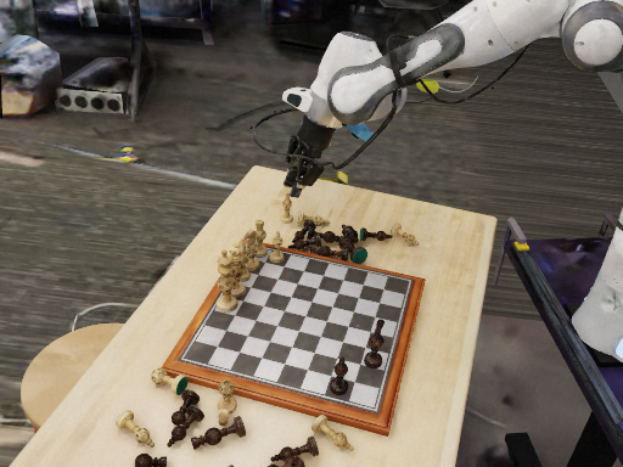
Which of the dark pawn at pixel <309, 448> and point <359, 100> is at the greater distance from the camera?
point <359, 100>
So how far away from us is point <383, 355> in this picture, in centimeters? Round it. Just the number.
111
Is point <251, 324> out past 200cm from the camera?
No
Depth to point <15, 353>, please. [centimeters] Round it. Just the number.
236
